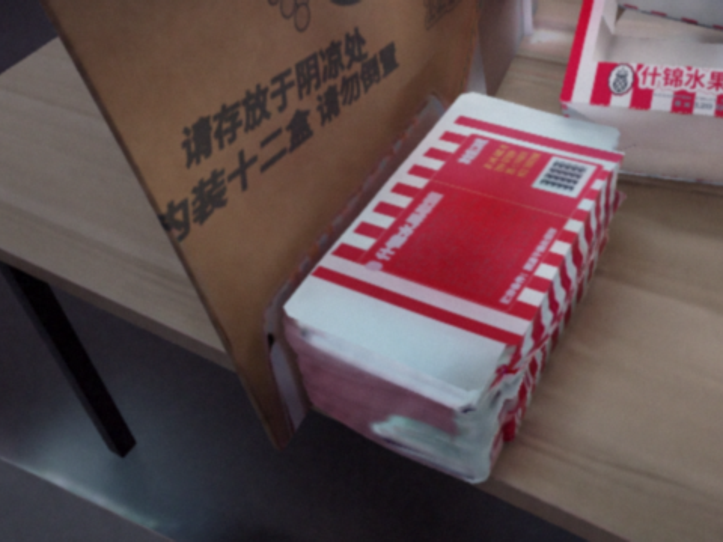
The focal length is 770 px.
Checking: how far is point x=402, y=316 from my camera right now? 496 mm.
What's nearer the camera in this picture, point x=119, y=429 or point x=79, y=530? Point x=79, y=530.
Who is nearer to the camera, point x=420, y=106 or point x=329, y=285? Point x=329, y=285.
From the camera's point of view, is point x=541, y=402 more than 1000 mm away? No.
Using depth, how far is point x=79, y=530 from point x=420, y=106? 644 mm.
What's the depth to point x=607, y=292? 661 mm.
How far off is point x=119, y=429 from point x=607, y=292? 1009 mm.
